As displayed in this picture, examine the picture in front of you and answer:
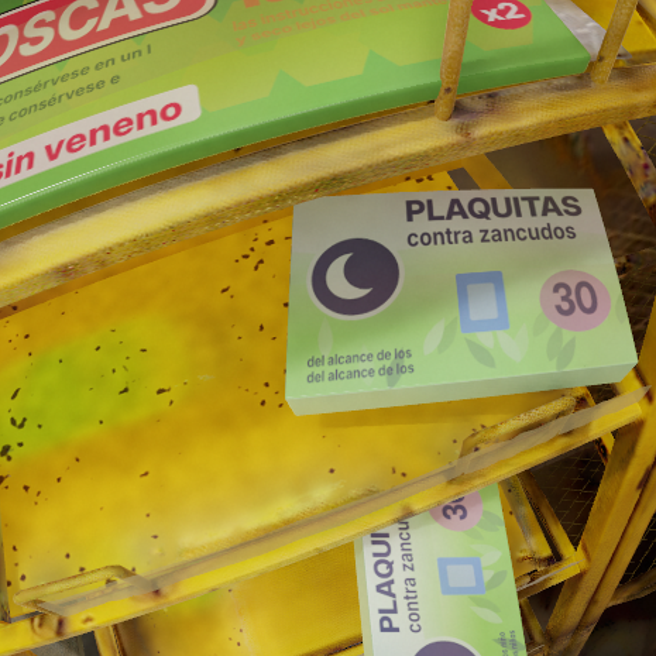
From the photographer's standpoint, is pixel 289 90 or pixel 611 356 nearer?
pixel 289 90

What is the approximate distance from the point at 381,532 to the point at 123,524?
11.5cm

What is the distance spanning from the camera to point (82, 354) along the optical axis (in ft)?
1.015

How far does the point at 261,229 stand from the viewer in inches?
13.47

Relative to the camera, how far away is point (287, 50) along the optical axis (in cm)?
14.2

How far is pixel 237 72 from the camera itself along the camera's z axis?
0.458 ft

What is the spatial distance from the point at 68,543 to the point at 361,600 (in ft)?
0.443

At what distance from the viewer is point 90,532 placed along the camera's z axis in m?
0.260

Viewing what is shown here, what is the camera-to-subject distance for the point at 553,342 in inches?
8.81

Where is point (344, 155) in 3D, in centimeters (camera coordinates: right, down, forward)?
(0.4, -3.9, 14.5)

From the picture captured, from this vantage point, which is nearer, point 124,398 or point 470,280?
point 470,280

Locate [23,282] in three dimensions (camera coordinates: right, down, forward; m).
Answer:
(-0.071, -0.011, 0.140)

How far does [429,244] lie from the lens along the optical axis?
0.817ft

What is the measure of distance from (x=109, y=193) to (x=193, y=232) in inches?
0.88

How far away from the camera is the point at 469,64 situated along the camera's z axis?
139 millimetres

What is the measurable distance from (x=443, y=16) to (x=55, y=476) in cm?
24.7

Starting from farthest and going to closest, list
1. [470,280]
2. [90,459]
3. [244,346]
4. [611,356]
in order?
[244,346] → [90,459] → [470,280] → [611,356]

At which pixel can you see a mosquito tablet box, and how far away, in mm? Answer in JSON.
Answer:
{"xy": [450, 288], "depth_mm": 240}
